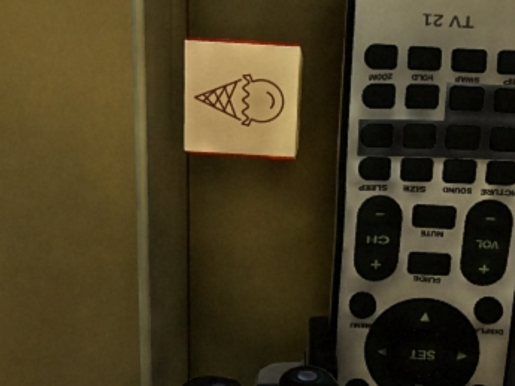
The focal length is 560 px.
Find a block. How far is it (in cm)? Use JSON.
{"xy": [261, 122], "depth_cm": 13.7}
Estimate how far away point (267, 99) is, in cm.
13.6
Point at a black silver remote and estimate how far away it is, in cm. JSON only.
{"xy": [466, 36], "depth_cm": 13.1}
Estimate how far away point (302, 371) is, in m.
0.121
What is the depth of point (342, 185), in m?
0.140
